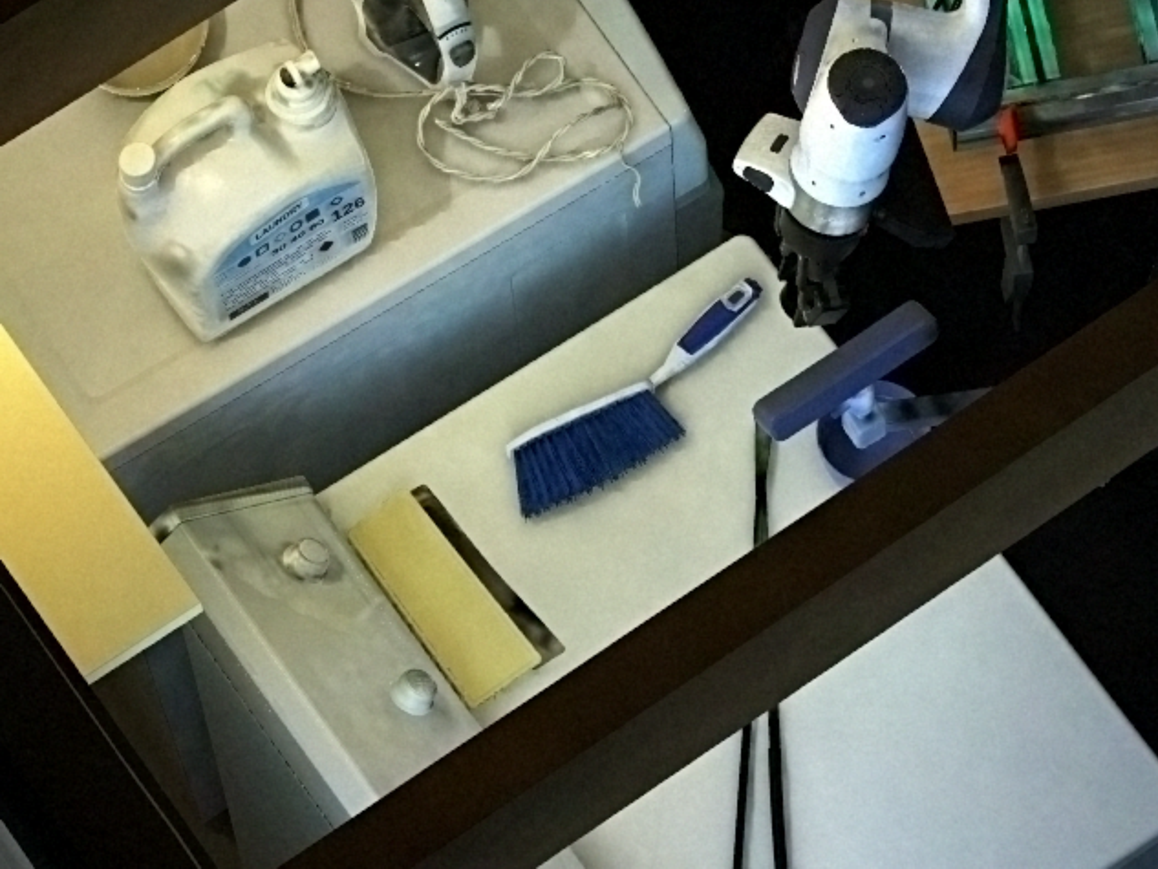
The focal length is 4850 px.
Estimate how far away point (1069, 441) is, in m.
2.90
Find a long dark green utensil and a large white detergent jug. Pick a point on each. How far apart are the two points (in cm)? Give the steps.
Long dark green utensil: pixel (776, 827), depth ~ 440.7 cm
Large white detergent jug: pixel (236, 203), depth ~ 438.6 cm
Offset across the image ~ 74.8 cm
Depth offset = 440.7 - 438.6 = 2.1 cm
Total distance = sqrt(offset across the image**2 + depth offset**2) = sqrt(74.8**2 + 2.1**2) = 74.8 cm
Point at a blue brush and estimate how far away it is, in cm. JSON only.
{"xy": [568, 439], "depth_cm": 455.5}
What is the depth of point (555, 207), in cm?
463.0
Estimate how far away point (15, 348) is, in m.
3.71
